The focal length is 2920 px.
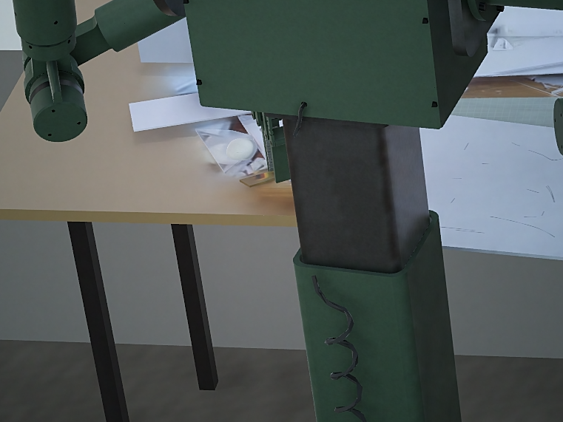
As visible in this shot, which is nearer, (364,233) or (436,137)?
(364,233)

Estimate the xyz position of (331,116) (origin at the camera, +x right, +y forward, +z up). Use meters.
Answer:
(0.057, 3.334, 0.108)

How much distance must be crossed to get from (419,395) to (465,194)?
1.361ft

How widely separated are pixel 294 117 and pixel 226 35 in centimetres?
12.9

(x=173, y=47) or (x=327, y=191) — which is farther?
(x=173, y=47)

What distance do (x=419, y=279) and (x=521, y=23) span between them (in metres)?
0.778

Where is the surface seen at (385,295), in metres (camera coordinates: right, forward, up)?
(0.124, 3.474, -0.101)

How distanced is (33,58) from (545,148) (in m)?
0.740

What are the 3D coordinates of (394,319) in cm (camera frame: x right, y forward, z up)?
(13.5, 348.9, -13.0)

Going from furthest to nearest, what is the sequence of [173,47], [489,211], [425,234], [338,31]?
[173,47] > [489,211] > [425,234] > [338,31]

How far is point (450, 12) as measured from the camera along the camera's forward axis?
319.4 cm

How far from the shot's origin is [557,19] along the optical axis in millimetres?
4162

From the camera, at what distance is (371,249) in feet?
11.331

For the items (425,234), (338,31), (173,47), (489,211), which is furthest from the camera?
(173,47)

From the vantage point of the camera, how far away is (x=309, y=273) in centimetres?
349.8

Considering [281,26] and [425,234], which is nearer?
[281,26]

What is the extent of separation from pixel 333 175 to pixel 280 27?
0.705 ft

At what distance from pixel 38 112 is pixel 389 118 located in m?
0.554

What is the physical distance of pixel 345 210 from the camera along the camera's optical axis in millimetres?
3436

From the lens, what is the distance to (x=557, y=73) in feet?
13.434

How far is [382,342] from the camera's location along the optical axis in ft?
11.536

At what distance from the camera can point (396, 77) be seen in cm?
326.9

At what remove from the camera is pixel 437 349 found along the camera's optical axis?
359.8cm
